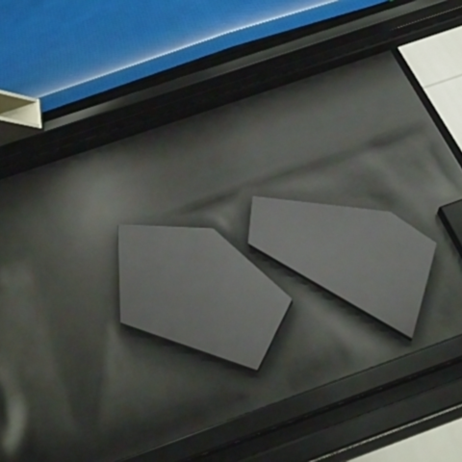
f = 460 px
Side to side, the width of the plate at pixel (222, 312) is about 2 inches.
